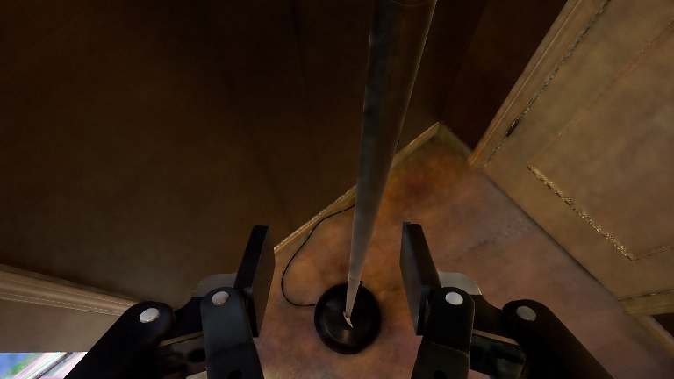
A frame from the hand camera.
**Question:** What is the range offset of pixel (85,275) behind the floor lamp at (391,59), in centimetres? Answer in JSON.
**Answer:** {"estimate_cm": 62.8}

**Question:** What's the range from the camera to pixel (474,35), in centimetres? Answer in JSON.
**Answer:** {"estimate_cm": 110.6}

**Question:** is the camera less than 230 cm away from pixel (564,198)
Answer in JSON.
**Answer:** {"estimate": true}

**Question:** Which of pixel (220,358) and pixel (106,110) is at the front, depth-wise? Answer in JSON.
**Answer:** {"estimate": "pixel (220,358)"}

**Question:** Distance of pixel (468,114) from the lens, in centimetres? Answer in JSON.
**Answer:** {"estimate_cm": 134.9}

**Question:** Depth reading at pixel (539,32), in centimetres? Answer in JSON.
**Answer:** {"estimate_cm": 93.5}

